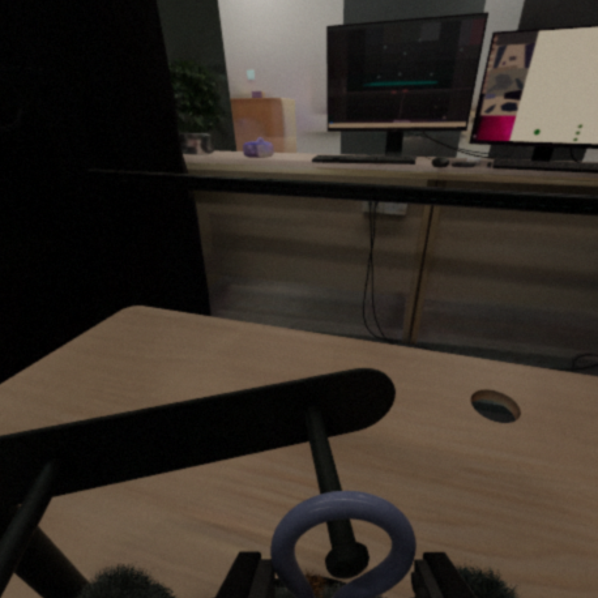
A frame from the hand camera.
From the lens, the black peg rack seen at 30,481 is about 8.9 cm away.
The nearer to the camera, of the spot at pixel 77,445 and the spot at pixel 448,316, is the spot at pixel 77,445.
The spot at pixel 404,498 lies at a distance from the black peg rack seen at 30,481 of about 25.3 cm.
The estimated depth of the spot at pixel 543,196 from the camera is 83.3 cm.
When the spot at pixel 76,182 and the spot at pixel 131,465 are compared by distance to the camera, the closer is the spot at pixel 131,465.
